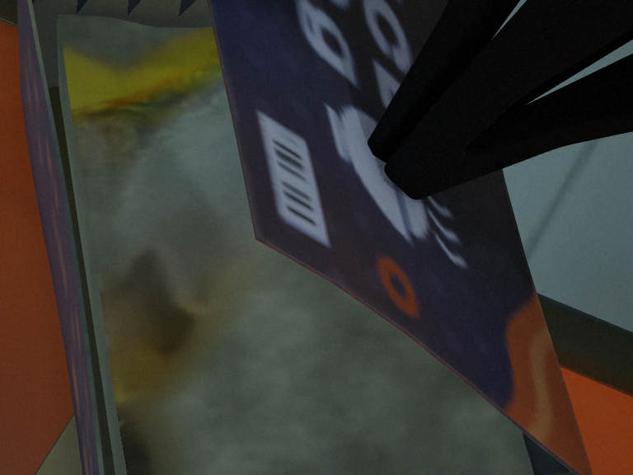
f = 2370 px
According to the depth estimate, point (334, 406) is 54.0 cm from the camera.
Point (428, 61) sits 47.3 cm from the camera.
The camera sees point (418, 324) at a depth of 45.7 cm.
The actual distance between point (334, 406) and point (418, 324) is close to 8.7 cm.
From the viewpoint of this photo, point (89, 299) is 58.8 cm away.
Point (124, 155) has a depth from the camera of 57.7 cm.
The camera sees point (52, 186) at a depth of 55.9 cm.
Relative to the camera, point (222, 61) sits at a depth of 44.5 cm.
